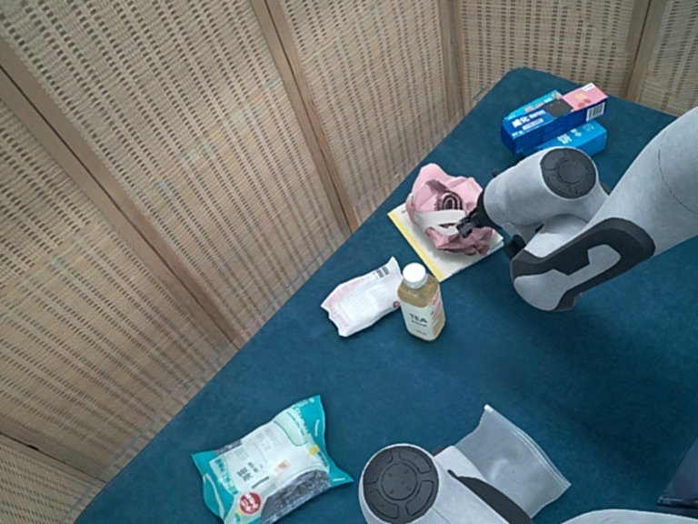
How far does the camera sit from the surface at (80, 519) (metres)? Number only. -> 0.99
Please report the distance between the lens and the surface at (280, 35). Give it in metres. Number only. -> 1.25
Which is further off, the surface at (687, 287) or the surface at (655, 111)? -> surface at (655, 111)
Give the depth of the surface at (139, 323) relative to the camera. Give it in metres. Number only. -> 1.36
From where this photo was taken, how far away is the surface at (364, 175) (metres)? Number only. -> 1.70
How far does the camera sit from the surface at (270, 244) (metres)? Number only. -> 1.55
